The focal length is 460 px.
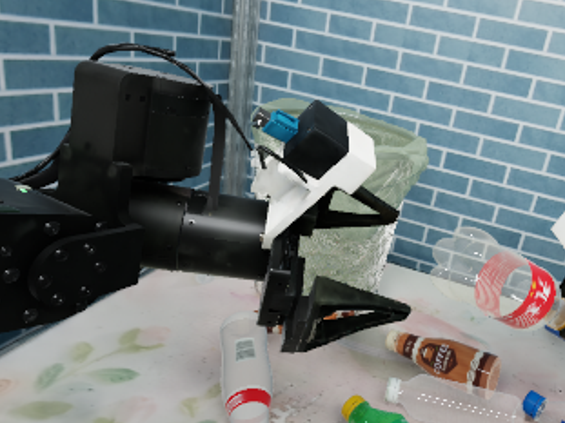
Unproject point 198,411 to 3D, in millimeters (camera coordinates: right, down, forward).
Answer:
(-85, 224, 556)

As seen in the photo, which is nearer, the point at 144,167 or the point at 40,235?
the point at 40,235

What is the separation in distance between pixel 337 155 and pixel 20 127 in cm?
50.3

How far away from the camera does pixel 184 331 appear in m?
0.689

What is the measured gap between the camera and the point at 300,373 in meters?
0.616

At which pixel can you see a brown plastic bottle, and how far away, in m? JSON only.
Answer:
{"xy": [418, 351], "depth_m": 0.611}

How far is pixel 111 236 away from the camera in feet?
0.878

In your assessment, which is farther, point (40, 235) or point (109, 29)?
point (109, 29)

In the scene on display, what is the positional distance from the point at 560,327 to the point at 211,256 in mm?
307

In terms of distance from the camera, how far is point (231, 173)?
104.8 centimetres

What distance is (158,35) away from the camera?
2.561 feet

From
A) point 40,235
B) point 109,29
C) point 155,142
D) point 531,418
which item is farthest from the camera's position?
point 109,29

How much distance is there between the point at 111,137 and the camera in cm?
27.7

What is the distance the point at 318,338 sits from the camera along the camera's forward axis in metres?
0.309

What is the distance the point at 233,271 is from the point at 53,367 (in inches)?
15.64

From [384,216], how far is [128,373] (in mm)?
398

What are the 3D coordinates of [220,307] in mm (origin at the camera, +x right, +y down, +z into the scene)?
(-82, 146, 746)

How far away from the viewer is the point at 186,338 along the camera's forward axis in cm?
67.4
